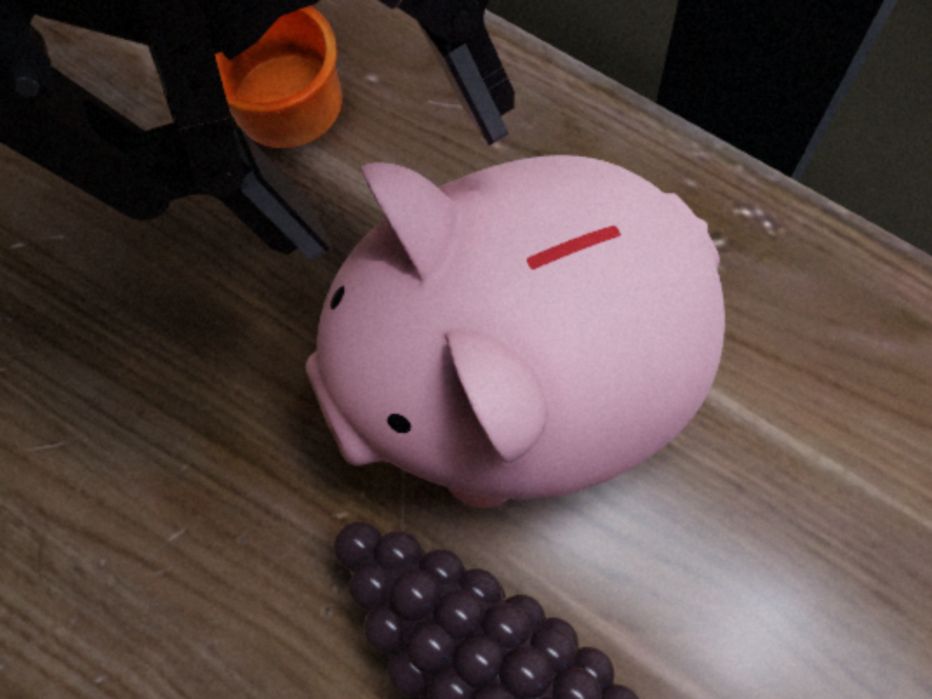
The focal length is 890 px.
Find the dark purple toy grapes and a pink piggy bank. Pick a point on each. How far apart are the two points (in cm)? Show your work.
Dark purple toy grapes: at (508, 692), depth ≈ 28.5 cm
Pink piggy bank: at (428, 331), depth ≈ 26.7 cm
Offset across the image ≈ 11.7 cm
Depth offset = 28.5 - 26.7 = 1.8 cm
Total distance = √(offset across the image² + depth offset²) = √(11.7² + 1.8²) = 11.8 cm
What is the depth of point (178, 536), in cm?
36.0
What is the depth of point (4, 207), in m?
0.407
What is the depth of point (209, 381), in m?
0.380
